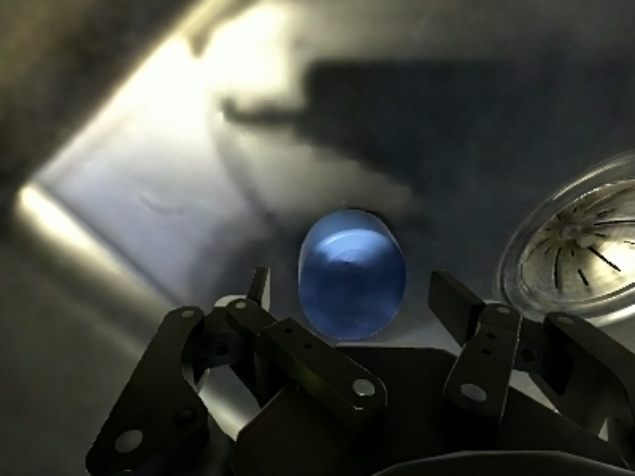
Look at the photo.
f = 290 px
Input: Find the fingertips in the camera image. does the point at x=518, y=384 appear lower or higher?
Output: Lower.
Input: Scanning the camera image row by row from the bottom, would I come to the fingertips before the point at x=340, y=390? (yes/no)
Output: No.
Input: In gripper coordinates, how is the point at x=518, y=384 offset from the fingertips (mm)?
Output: right 149 / down 112 / forward 34
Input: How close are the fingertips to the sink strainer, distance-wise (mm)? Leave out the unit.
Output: 176
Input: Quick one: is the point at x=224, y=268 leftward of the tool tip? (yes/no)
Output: Yes.
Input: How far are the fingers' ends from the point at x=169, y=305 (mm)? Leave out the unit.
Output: 118
